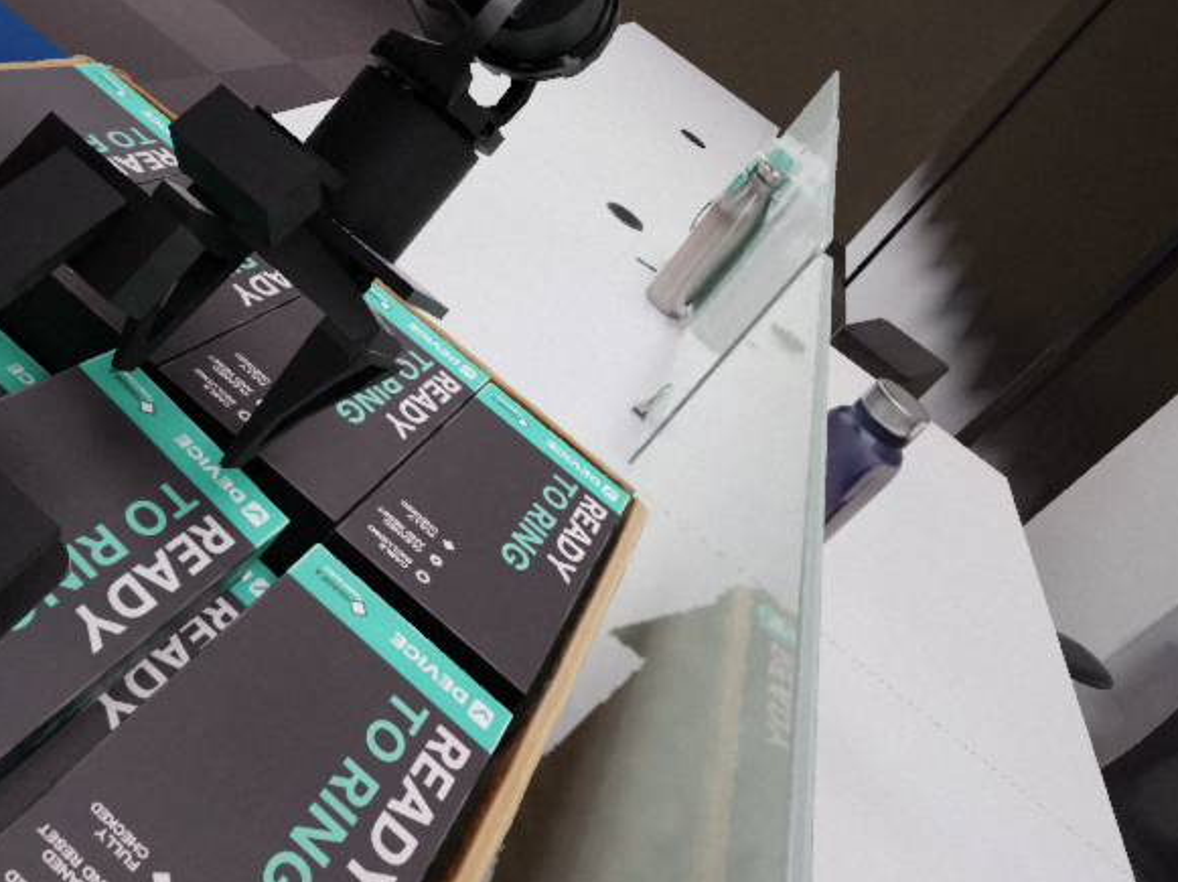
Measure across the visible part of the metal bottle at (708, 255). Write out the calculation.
Physical span ≈ 25.5 cm
Edge pixels: (661, 314), (778, 168)
Span in pixels = √((778 - 661)² + (314 - 168)²) = 187 px
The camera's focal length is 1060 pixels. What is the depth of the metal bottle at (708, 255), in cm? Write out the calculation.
Depth = focal length × physical span / span in pixels = 1060 × 25.5 / 187 = 144.5 cm
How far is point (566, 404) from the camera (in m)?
1.138
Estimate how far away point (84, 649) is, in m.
0.341
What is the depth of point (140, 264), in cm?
23.8
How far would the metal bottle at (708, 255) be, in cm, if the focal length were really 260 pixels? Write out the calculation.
Depth = focal length × physical span / span in pixels = 260 × 25.5 / 187 = 35.5 cm
